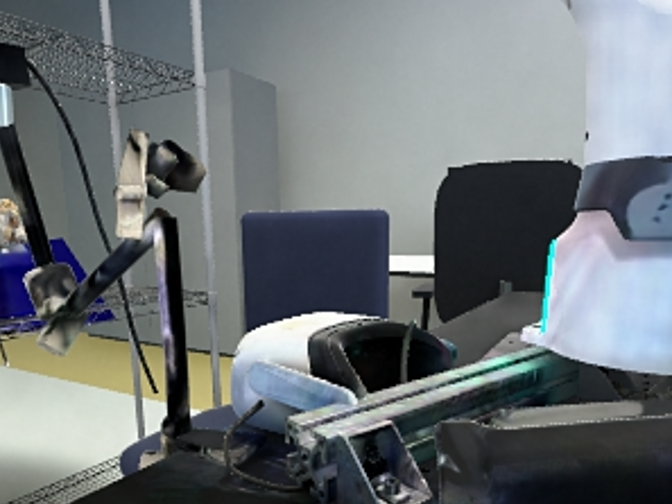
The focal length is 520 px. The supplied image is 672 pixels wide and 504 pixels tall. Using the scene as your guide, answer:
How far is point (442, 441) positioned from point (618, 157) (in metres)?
0.232

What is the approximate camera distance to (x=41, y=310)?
39.6 centimetres

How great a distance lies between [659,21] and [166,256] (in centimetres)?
34.6

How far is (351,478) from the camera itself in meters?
0.258

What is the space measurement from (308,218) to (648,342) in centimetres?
98.7

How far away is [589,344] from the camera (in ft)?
1.172

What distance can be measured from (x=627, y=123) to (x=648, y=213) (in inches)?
2.39

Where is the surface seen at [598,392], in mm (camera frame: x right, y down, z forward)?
(226, 127, 432)

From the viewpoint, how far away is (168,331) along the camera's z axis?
366 millimetres

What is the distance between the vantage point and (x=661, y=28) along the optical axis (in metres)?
0.341

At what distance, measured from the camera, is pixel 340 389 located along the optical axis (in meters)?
0.322

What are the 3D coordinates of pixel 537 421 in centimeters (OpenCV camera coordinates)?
(10.6, 9.3, 26.2)

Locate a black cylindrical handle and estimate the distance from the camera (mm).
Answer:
[598,446], 227 mm

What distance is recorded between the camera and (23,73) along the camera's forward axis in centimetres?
43.7

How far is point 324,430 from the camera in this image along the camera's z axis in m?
0.274
